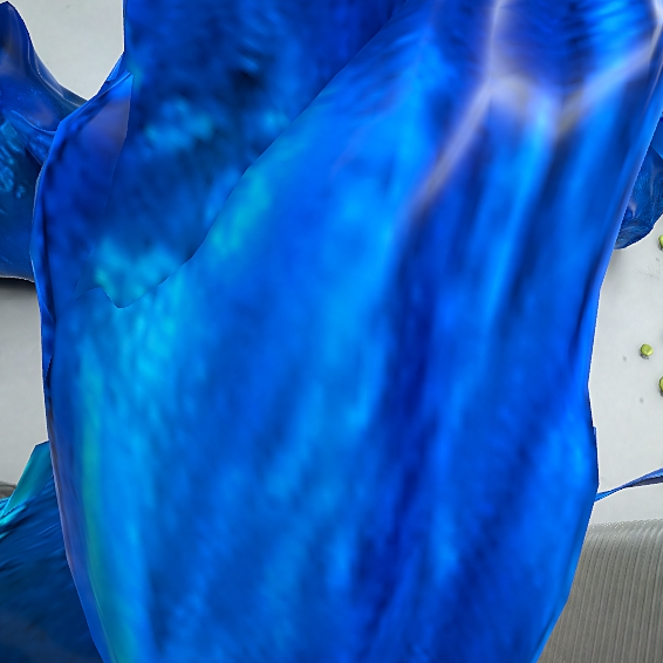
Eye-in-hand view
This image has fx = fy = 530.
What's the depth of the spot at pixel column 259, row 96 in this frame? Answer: 4.8 cm
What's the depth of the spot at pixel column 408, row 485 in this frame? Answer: 4.9 cm
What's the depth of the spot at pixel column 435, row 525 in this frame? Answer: 5.2 cm
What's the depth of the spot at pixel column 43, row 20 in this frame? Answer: 54.5 cm
